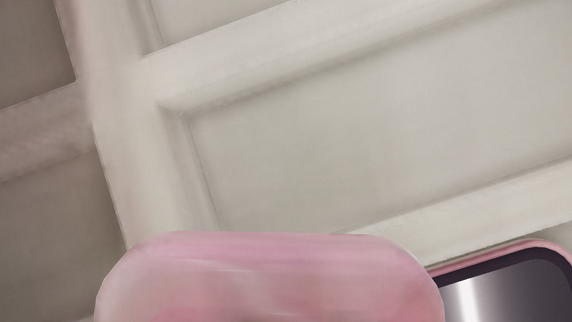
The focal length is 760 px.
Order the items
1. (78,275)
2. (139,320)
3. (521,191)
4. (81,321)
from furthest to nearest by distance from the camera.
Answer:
(78,275) > (81,321) > (521,191) > (139,320)

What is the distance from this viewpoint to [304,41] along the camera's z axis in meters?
0.194

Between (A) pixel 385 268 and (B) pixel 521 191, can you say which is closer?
(A) pixel 385 268

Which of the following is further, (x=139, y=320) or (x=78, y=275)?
(x=78, y=275)

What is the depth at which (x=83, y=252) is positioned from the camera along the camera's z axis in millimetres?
223

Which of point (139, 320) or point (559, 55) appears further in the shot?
point (559, 55)

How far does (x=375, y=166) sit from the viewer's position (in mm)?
212

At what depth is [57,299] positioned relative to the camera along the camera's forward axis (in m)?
0.223

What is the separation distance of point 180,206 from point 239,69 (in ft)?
0.127

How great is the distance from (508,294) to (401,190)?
0.133 feet

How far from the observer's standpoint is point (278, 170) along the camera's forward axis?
0.216 meters

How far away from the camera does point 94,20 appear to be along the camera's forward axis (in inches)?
8.03

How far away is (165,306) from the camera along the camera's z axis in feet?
0.340

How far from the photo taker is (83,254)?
223 mm

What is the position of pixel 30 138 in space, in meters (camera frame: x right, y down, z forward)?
(-0.069, -0.006, 0.205)

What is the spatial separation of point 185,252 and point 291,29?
0.102m

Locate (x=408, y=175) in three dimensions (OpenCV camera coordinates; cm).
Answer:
(3.4, 0.4, 21.1)

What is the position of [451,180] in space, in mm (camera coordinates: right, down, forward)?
(46, 5, 209)

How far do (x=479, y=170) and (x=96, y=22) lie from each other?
0.366ft

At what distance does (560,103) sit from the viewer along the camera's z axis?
0.206 meters

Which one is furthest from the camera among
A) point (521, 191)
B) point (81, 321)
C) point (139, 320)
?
point (81, 321)

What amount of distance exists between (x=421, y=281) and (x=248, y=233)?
0.027 meters

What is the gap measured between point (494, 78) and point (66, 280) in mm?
136
